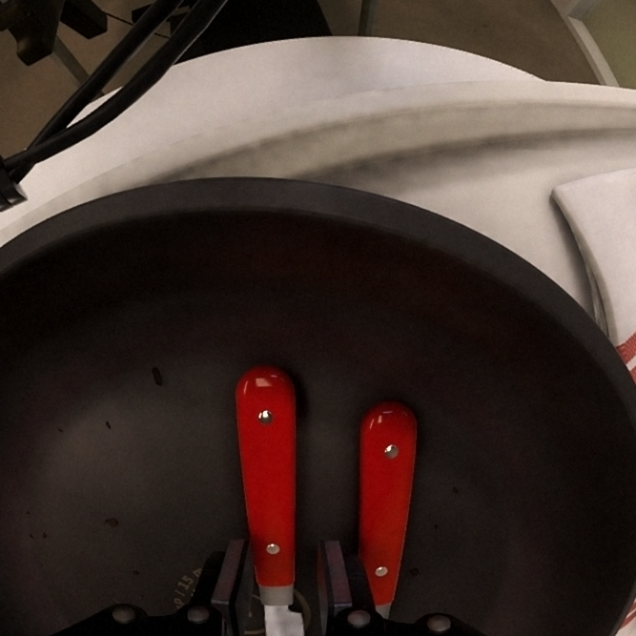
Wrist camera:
The depth of the red handled cutlery located at [394, 435] is 11.0 cm.
The distance between the lens and the red handled knife located at [263, 414] is 10.7 cm.
The red handled cutlery located at [394, 435] and the red handled knife located at [263, 414] sit about 4.3 cm from each other.
The point at [318, 439] lies at roughly 11.8 cm from the camera.
The distance between the lens and the point at [446, 31] is 90.7 cm.
From the point at [478, 368] to the point at [318, 439] it is 5.8 cm.
The distance between the lens and the point at [143, 409] is 11.5 cm.
